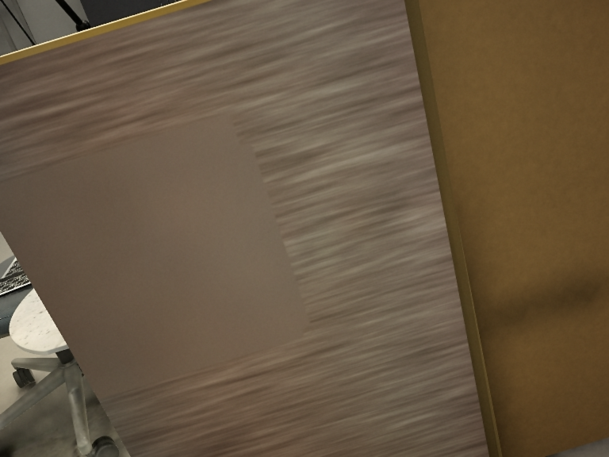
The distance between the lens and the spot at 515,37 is 77.6 centimetres.
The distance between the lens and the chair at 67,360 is 165.8 centimetres.
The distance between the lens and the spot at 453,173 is 84.5 centimetres.
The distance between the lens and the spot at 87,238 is 81.1 centimetres.
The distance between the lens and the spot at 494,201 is 87.3 centimetres.
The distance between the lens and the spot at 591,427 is 109.0 centimetres.
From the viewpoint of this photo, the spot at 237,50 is 73.3 centimetres away.
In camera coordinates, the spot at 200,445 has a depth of 98.5 centimetres.
